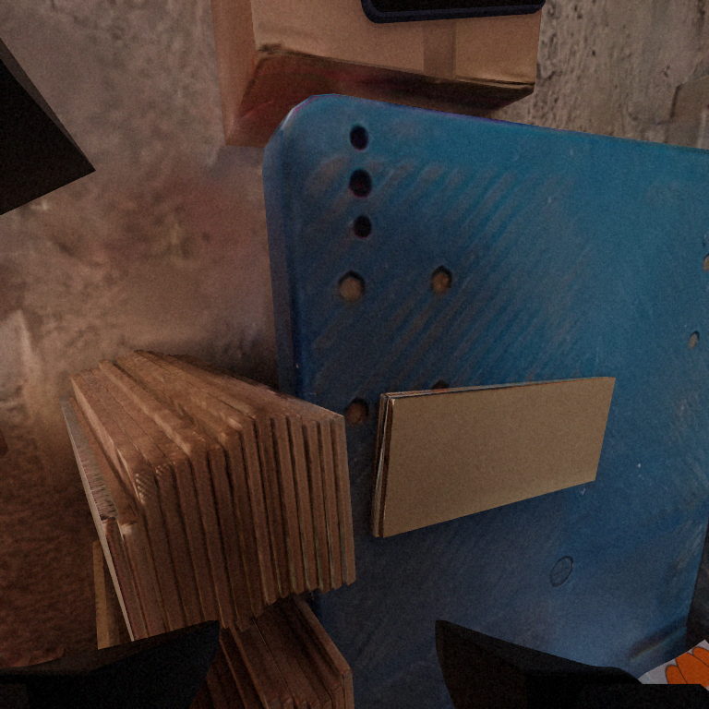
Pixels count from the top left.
For the surface at (102, 574) versus the surface at (162, 613), closer to the camera is the surface at (162, 613).
Behind the surface at (454, 702), at a greater camera distance, sits the surface at (314, 523), by 8.4 centimetres.
The z-distance from the camera to the brown wooden slat near (193, 530) is 18.4 centimetres.
Along the camera's viewing axis, the surface at (437, 409) is 27.9 centimetres out.
From the lens, the surface at (593, 414) is about 36.3 centimetres away.
The distance between the lens and the surface at (338, 691) is 23.3 centimetres.
